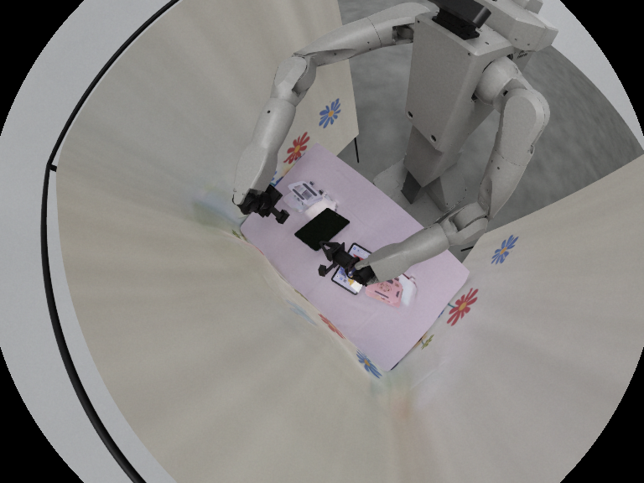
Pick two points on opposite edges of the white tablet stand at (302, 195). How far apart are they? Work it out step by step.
True size: about 16.5 cm
Edges: (291, 208), (314, 182)
Size in the image = sqrt((314 - 291)^2 + (208 - 182)^2) = 35 px
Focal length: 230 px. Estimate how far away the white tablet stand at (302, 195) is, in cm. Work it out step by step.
Distance from the camera = focal length * true size / size in the image = 230 * 16.5 / 35 = 108.4 cm
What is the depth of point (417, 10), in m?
0.40
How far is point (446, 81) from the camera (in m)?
0.42
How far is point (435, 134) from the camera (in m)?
0.63
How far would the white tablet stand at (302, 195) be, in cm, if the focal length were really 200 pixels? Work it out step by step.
Distance from the camera = focal length * true size / size in the image = 200 * 16.5 / 35 = 94.3 cm
